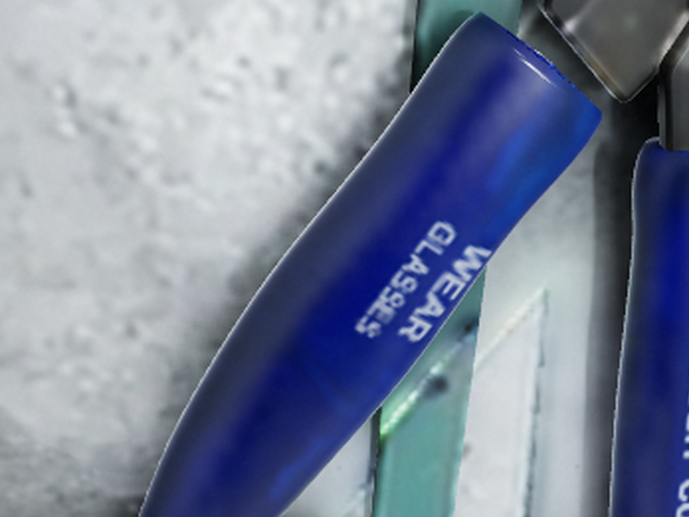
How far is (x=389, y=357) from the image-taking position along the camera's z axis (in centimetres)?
11.3

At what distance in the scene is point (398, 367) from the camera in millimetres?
114

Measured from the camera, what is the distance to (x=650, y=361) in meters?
0.117

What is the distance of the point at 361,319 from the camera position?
11.0 centimetres

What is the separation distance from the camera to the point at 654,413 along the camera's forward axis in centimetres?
11.9

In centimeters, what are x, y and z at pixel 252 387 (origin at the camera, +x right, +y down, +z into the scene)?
(-1.0, 1.5, 11.3)

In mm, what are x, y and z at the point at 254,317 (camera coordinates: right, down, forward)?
(-10, 7, 112)

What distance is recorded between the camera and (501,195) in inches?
4.17

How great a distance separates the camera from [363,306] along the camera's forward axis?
11.0 centimetres

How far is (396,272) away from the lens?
108mm

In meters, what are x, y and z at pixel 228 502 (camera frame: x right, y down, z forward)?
(-0.014, 0.029, 0.118)

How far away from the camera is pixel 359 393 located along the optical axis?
114 mm
